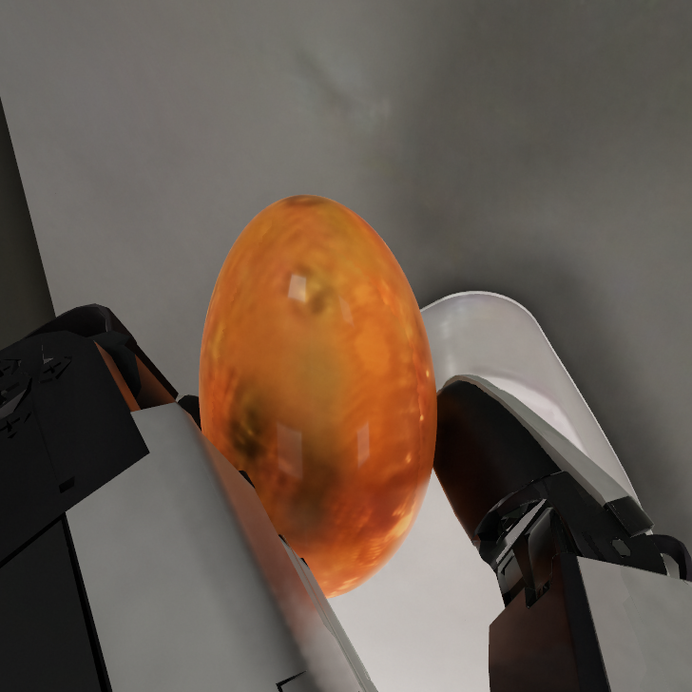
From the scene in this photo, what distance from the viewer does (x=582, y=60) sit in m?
0.184

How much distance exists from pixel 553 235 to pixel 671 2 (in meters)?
0.097

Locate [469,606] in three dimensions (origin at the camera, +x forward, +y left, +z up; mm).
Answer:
(221, -65, -138)

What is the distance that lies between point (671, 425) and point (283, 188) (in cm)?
26.6

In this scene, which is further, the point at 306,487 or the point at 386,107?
the point at 386,107

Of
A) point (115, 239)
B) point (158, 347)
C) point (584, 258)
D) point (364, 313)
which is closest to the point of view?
point (364, 313)

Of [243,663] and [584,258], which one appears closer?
[243,663]

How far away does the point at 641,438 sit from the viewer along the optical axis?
0.260m

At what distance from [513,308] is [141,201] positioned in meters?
0.223

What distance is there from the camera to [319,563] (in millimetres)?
101

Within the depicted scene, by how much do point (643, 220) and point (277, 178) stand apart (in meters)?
0.187

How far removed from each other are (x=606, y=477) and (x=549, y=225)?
0.164 m

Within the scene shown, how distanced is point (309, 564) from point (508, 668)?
0.046 meters

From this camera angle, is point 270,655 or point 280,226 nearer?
point 270,655

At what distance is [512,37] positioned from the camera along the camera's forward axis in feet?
0.606

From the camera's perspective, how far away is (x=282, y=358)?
3.22 inches

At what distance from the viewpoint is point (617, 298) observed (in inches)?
8.89

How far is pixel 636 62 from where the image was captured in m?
0.181

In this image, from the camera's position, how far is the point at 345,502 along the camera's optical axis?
0.299 feet

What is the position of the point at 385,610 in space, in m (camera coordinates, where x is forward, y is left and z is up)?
(0.236, -0.022, -0.149)

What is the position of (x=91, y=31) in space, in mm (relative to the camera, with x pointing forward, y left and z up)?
(213, 129, 160)

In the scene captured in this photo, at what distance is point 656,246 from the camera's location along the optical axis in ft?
0.693

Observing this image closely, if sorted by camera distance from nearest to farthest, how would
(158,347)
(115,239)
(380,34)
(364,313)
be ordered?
(364,313), (380,34), (115,239), (158,347)
